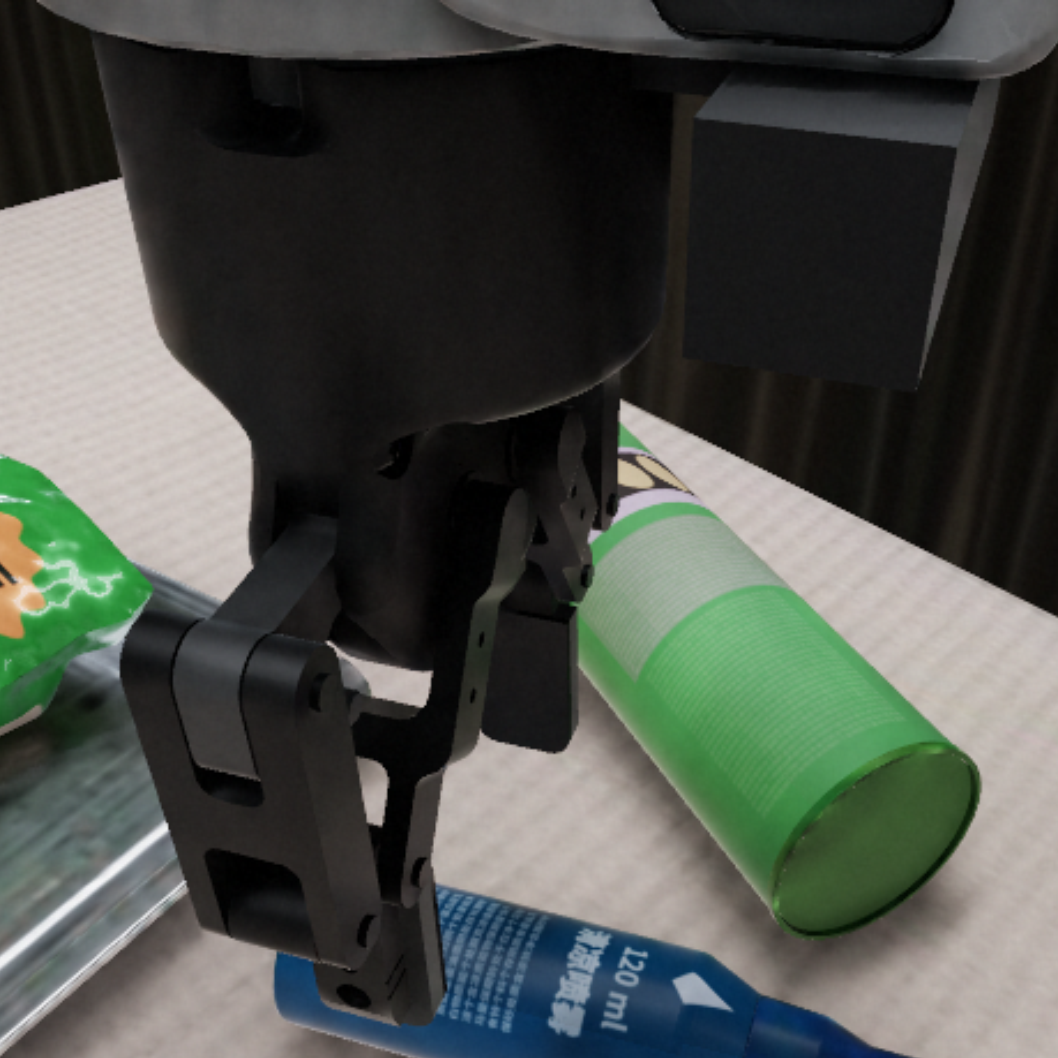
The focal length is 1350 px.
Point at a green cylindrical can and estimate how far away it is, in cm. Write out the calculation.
Location: (692, 621)
Edges: (661, 770), (814, 611)
Size in the image = √((814 - 661)² + (770 - 611)²) = 221 px
Real size ≈ 6.3 cm
Depth = focal length · real size / size in the image = 1350 · 6.3 / 221 = 38.5 cm
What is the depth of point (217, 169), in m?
0.157
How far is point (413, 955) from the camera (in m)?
0.234
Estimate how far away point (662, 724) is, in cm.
37.8
